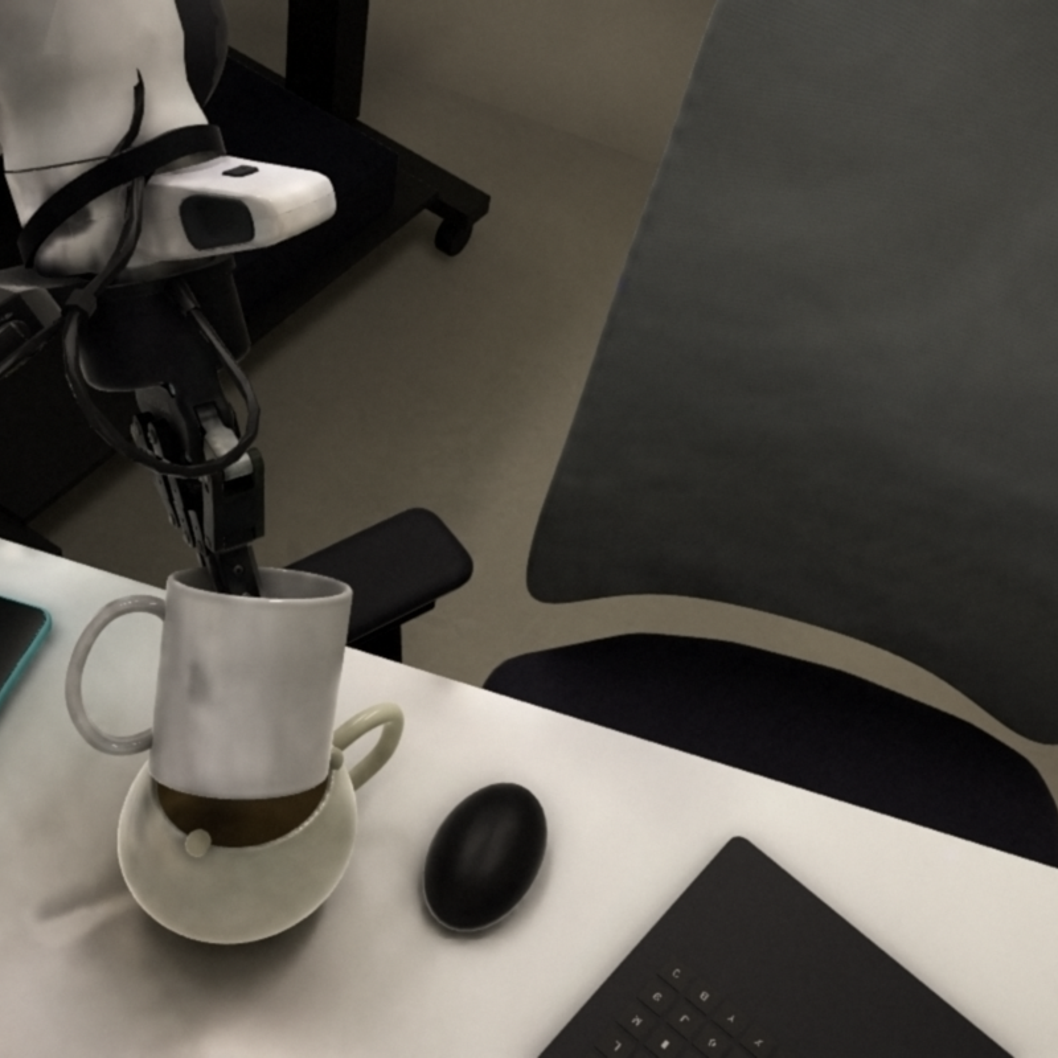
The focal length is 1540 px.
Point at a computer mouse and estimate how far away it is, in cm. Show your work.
Pixel: (507, 819)
Edges: (449, 928), (520, 785)
Size in pixels = sqrt((520 - 449)^2 + (928 - 785)^2) = 160 px
Real size: about 8.9 cm
Distance = focal length * real size / size in pixels = 1540 * 8.9 / 160 = 85.7 cm
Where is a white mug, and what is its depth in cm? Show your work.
Pixel: (258, 708)
Edges: (68, 658), (338, 695)
Size in pixels = sqrt((338 - 68)^2 + (695 - 658)^2) = 273 px
Real size: about 11.9 cm
Distance = focal length * real size / size in pixels = 1540 * 11.9 / 273 = 67.1 cm
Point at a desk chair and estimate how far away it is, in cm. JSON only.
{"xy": [1008, 286], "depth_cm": 100.7}
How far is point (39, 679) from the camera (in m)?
0.864
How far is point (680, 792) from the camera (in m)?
0.928
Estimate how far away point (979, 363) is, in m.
1.035
